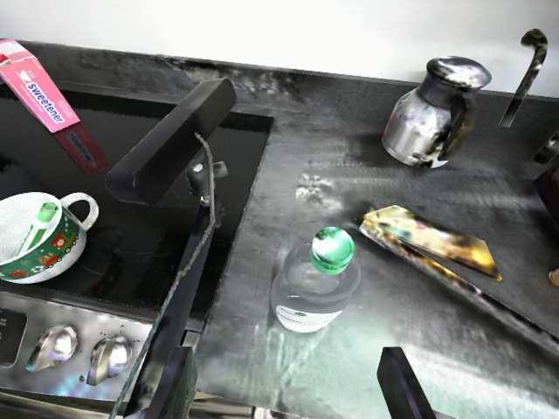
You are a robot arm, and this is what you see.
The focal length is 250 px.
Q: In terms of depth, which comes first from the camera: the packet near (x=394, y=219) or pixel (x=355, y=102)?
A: The packet near (x=394, y=219).
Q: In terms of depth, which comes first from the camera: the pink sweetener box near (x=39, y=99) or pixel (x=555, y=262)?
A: Pixel (x=555, y=262).
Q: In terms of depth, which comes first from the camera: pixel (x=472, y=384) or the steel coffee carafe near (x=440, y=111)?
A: Pixel (x=472, y=384).
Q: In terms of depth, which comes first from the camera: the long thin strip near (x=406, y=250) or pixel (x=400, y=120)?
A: The long thin strip near (x=406, y=250).
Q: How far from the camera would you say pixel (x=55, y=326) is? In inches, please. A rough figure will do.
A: 13 in.
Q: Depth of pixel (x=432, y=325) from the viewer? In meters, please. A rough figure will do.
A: 0.37 m.
